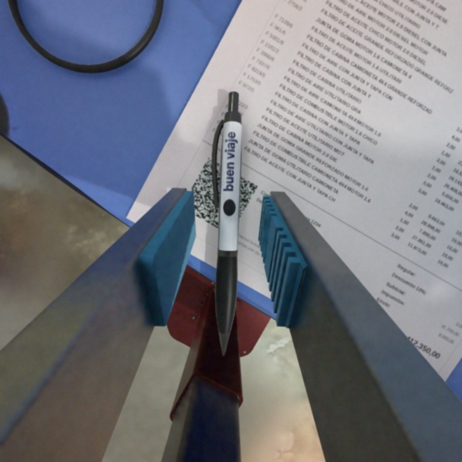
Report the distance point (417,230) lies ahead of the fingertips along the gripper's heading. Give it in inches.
Roughly 0.7 inches ahead of the tips.

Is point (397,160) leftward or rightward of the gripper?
Right, judging by the image.

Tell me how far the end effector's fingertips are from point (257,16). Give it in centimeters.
My estimate: 10.5 centimeters.

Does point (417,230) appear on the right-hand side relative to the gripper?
Yes

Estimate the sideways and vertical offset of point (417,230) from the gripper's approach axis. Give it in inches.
Go 4.1 inches right and 0.6 inches down.

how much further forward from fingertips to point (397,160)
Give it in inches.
It's 1.4 inches.

